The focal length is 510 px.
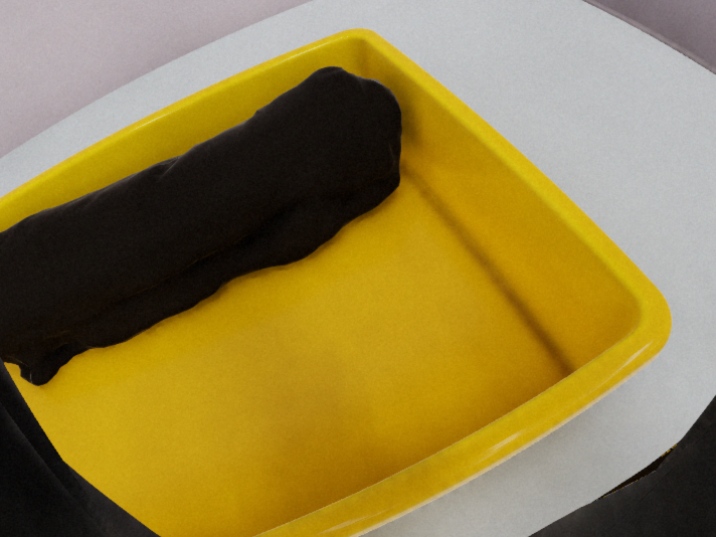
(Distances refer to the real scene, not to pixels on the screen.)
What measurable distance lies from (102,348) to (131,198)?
8.7 cm

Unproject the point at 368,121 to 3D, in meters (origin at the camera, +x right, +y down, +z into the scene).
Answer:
(0.005, -0.073, 0.244)

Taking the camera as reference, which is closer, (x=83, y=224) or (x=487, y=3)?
(x=83, y=224)

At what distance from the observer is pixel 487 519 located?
7.03 inches

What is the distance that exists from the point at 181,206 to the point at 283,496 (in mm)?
142

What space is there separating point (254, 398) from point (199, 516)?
0.061m

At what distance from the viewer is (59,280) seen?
0.737 ft

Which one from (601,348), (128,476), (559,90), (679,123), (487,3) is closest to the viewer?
(601,348)

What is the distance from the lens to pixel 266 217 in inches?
9.72

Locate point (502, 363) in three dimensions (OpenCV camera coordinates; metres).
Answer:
(0.064, 0.042, 0.215)

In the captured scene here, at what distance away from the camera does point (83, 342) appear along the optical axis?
24.5cm

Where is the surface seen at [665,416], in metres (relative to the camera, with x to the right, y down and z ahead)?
(0.133, 0.066, 0.186)

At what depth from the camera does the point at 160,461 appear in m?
0.212

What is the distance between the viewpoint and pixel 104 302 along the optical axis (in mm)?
235

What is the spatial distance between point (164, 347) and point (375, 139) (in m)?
0.153

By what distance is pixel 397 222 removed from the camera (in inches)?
10.73

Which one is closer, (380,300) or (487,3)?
(380,300)

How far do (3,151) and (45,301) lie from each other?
0.313m

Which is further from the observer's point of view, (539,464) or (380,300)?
(380,300)

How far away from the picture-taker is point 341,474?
0.649 ft

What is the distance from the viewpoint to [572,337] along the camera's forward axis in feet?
0.648

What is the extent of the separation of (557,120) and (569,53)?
9.0cm

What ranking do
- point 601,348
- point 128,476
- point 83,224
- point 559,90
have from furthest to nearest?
point 559,90 → point 83,224 → point 128,476 → point 601,348
